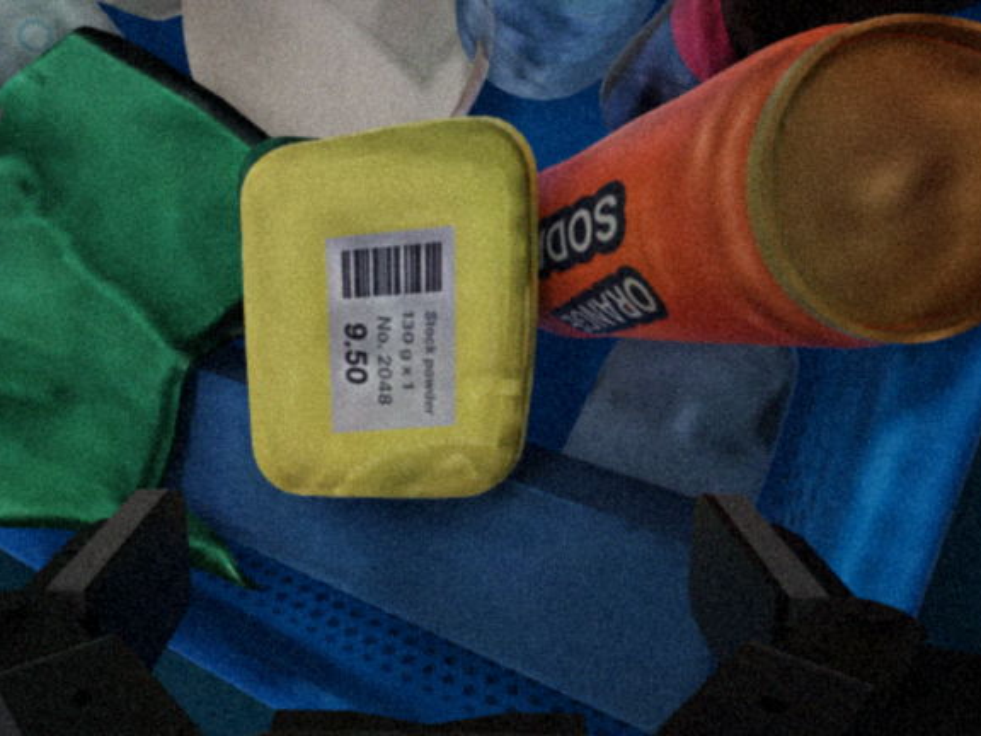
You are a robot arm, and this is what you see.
Would the yellow box seen at (428, 317) make it through a 2 inches-wide passage? (Y/N)

N

Which has the larger distance to the camera, the green cloth seen at (67, 385) or the yellow box seen at (428, 317)?

the green cloth

Give me the range from the camera to the orange can seen at (818, 239). A rough figure will do.

approximately 5 inches

